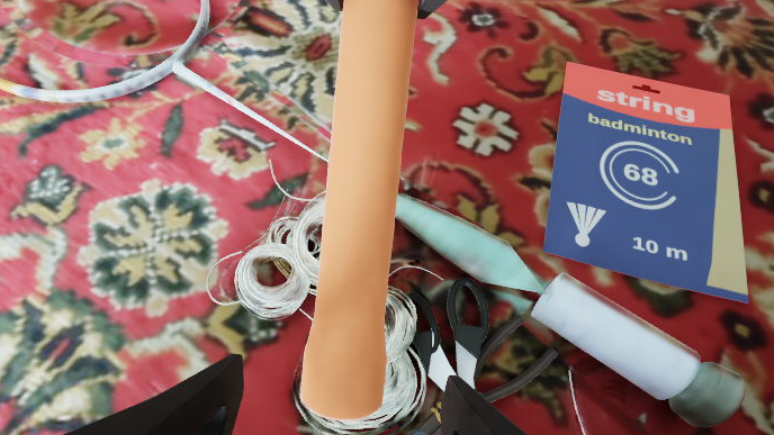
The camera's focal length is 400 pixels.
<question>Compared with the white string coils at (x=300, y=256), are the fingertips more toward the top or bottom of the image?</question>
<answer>Bottom.</answer>
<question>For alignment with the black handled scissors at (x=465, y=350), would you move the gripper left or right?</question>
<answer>Right.</answer>
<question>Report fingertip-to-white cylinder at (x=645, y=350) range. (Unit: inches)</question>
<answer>6.9 inches.</answer>
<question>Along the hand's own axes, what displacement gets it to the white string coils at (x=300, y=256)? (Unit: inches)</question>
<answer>1.3 inches to the left; 0.6 inches down; 4.8 inches forward.</answer>
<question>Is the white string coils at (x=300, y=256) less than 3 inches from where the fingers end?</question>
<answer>No.</answer>
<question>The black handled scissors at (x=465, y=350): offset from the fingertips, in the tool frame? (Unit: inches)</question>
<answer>2.4 inches to the right; 2.4 inches down; 3.9 inches forward.</answer>
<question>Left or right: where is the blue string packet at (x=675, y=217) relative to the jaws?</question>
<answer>Right.</answer>
